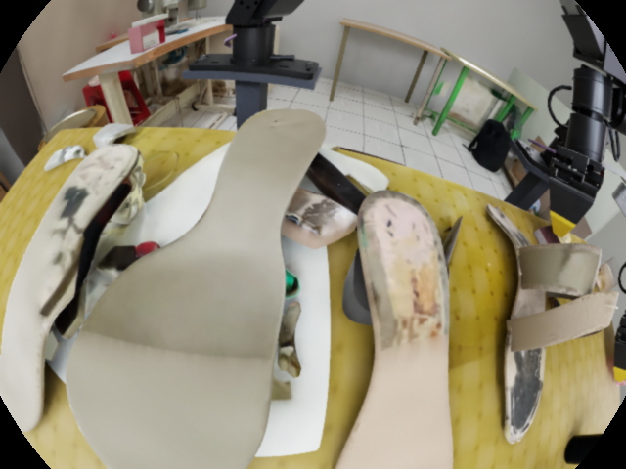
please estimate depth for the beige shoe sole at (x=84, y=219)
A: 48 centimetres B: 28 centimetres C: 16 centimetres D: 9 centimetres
D
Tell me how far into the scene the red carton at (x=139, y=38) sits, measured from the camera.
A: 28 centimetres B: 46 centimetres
B
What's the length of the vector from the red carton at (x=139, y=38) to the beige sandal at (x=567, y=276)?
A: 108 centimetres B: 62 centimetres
A
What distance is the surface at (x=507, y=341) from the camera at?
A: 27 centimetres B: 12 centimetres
B
